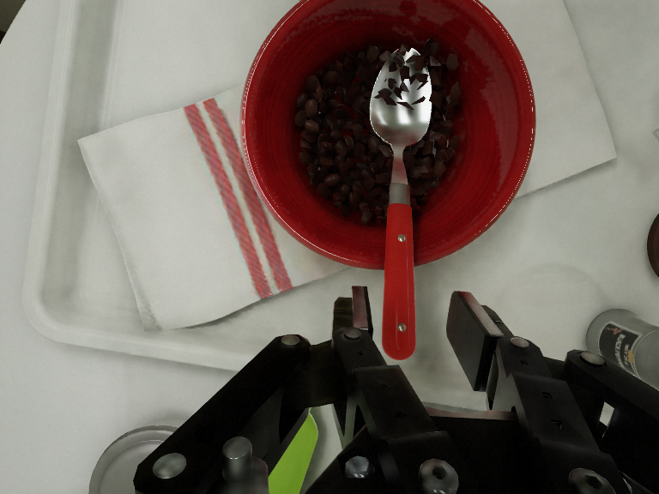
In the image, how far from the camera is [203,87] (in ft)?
0.925

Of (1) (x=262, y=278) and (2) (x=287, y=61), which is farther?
(1) (x=262, y=278)

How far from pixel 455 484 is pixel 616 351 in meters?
0.262

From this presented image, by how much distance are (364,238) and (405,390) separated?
0.165 meters

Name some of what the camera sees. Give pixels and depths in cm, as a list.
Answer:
- red handled spoon [398, 287]: 21.0 cm

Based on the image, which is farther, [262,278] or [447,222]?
[262,278]

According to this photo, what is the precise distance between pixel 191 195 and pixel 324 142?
9.6 centimetres

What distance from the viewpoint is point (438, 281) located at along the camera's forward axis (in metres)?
0.287

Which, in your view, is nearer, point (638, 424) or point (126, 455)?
point (638, 424)

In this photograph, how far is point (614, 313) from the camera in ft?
0.919

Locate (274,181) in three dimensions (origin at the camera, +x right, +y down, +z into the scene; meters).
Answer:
(-0.033, -0.039, 0.236)

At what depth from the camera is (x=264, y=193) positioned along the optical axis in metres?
0.226

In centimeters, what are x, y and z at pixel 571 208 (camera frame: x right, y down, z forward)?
(17.1, -2.7, 28.3)

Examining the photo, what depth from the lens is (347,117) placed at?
273 mm

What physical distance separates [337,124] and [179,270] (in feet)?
0.479

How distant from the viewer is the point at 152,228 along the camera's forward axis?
0.268 meters

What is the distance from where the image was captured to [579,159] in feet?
0.900

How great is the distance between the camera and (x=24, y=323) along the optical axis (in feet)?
0.984
